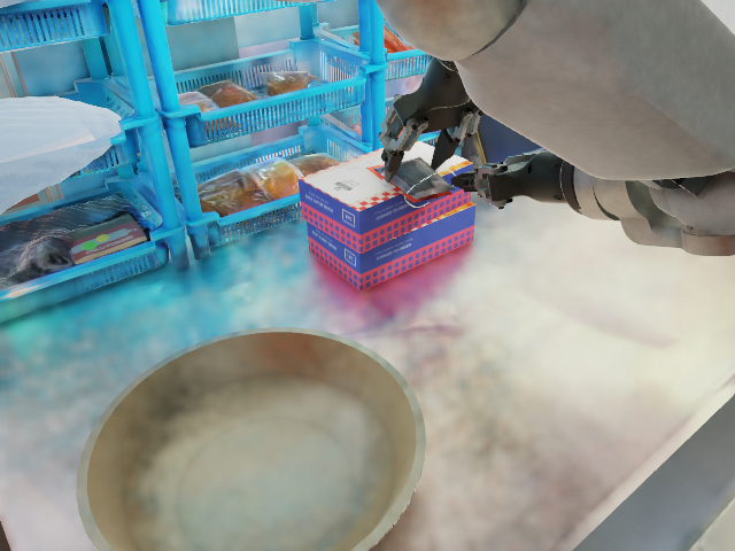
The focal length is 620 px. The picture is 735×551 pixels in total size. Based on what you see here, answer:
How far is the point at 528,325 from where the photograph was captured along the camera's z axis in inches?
25.60

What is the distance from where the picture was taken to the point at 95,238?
0.731 meters

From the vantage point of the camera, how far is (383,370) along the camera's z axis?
20.35 inches

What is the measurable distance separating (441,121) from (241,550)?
0.423 m

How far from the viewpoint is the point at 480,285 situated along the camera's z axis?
713mm

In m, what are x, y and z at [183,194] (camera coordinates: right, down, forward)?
(-0.215, -0.095, 0.722)

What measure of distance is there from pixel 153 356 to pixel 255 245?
8.85 inches

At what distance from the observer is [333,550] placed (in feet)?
1.410

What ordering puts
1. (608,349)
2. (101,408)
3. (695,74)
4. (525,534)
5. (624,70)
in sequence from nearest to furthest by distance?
(624,70) → (695,74) → (525,534) → (101,408) → (608,349)

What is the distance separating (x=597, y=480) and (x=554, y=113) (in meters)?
0.312

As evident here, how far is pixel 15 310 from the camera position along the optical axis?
0.675 metres

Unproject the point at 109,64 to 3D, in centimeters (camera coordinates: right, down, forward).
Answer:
(-33.0, -27.0, 79.1)

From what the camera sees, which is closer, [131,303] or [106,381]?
[106,381]

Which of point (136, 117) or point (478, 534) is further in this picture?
point (136, 117)

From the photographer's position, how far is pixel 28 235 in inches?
29.54

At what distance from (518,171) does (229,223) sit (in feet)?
1.210

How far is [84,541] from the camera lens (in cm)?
45.7

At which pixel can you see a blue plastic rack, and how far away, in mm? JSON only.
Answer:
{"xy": [175, 115], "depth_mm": 665}
